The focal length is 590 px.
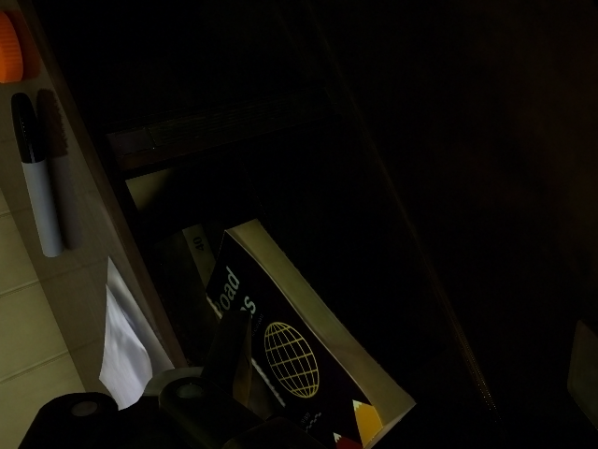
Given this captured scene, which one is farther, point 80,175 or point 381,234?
point 381,234

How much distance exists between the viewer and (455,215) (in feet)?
1.643

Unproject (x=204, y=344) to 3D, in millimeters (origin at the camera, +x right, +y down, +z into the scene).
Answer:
(-95, 120, 586)

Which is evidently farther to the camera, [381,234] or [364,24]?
[381,234]

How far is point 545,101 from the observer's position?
0.412 meters

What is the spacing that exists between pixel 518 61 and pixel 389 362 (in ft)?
0.993

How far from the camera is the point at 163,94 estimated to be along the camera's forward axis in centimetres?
74.9

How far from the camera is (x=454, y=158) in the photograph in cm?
48.4

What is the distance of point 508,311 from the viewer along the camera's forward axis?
19.26 inches

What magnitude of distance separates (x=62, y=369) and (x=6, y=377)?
2.13 inches

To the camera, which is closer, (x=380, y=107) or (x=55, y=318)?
(x=380, y=107)

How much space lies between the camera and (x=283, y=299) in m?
0.441

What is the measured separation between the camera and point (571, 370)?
15.7 centimetres

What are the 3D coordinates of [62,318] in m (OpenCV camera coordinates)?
(-0.240, 0.095, 0.595)

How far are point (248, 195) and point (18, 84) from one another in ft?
0.672

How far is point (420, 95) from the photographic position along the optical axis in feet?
1.612

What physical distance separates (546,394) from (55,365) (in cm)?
48.5
